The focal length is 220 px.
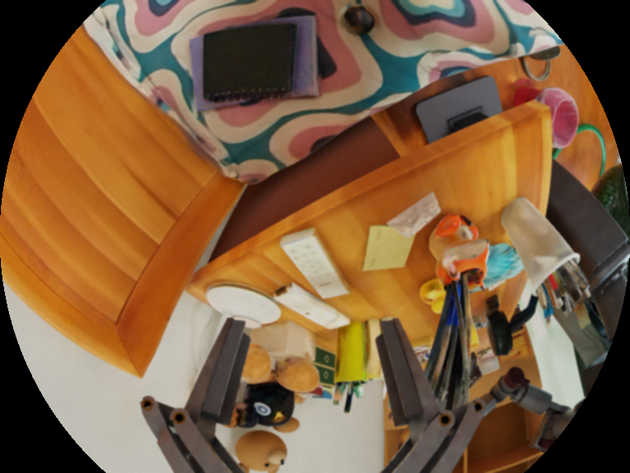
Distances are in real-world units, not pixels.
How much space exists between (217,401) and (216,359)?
0.024 meters

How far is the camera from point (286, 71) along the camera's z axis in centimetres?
26.6

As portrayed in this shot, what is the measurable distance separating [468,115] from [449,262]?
2.783 ft

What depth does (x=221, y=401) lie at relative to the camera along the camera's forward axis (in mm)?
72

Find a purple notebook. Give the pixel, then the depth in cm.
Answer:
[303,66], 27.0 cm

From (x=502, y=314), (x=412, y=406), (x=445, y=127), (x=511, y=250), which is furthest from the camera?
(x=445, y=127)

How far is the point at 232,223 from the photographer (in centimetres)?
49.7

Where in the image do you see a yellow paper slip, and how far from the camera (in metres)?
(389, 254), 0.264 metres

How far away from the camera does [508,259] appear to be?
0.787ft

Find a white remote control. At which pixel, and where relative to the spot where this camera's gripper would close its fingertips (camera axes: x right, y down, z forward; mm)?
(304, 257), offset (-11, -28, 121)

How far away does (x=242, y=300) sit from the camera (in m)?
0.351

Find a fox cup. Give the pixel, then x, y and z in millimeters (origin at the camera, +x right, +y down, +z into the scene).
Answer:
(463, 255), at (147, 19, 179)

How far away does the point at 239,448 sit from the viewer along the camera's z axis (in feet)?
0.860

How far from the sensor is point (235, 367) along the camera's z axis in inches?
3.98

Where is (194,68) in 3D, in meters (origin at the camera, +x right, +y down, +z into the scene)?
(-0.205, -0.286, 0.252)

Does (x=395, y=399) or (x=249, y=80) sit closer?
(x=395, y=399)

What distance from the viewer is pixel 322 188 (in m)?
0.328

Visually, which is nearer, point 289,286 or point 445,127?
point 289,286

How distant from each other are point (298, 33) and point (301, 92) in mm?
105

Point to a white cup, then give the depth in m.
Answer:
(526,238), 0.159 m

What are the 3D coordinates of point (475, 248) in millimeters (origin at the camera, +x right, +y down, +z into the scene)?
(160, 12, 176)

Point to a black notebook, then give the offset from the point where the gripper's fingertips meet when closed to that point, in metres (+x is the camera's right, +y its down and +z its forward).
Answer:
(264, 62), offset (-0.076, -0.320, 0.116)

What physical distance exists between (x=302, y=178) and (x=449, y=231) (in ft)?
0.932
